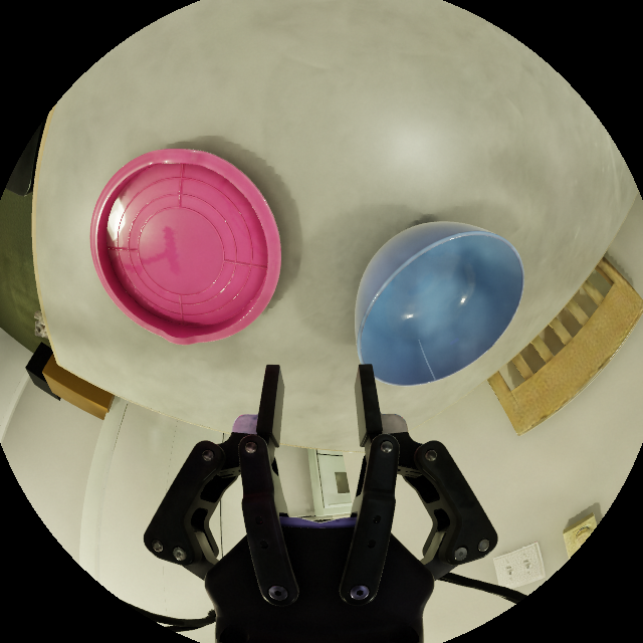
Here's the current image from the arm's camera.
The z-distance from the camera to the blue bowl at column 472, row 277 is 193mm.
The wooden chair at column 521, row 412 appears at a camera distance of 337mm.
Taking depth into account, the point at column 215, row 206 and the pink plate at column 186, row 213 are 25mm apart.
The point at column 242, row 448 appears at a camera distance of 80mm.
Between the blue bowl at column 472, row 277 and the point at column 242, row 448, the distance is 229mm.
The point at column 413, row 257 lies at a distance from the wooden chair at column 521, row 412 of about 478mm.
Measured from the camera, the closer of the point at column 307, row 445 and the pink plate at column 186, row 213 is the pink plate at column 186, row 213.
